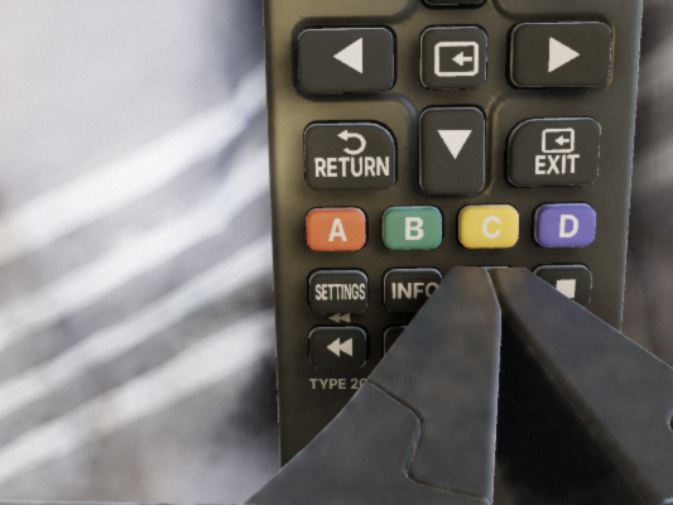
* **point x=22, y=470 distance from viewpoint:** 13 cm
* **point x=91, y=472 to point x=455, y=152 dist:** 7 cm
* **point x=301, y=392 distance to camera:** 11 cm
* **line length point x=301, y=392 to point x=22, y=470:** 4 cm
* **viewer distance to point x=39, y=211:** 11 cm
